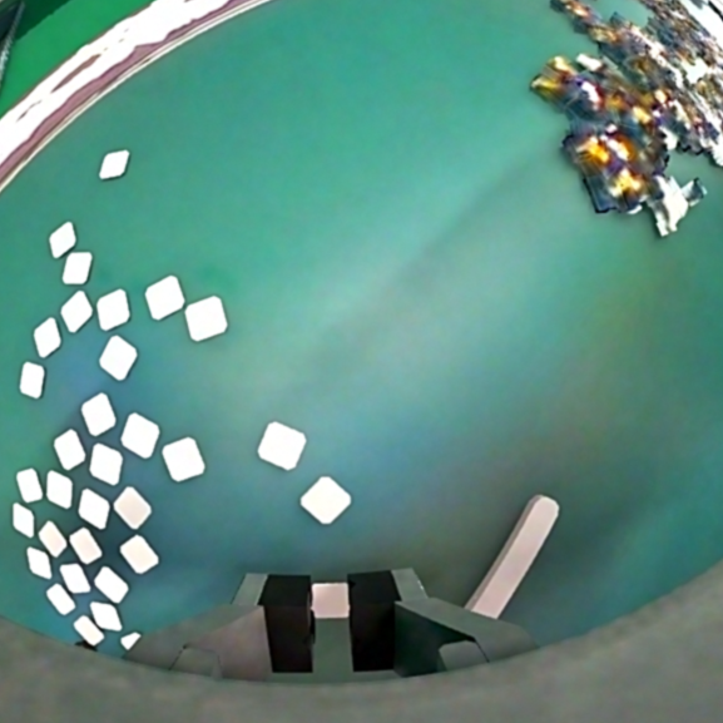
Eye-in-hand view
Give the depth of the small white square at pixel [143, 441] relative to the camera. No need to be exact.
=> about 8 centimetres
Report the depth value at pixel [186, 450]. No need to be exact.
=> about 9 centimetres
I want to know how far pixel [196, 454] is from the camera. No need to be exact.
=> about 9 centimetres
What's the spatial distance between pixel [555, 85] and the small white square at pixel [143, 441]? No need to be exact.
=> about 18 centimetres
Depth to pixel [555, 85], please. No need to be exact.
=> about 10 centimetres
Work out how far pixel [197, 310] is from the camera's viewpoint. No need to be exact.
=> about 9 centimetres
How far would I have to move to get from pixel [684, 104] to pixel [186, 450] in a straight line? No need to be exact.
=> about 27 centimetres
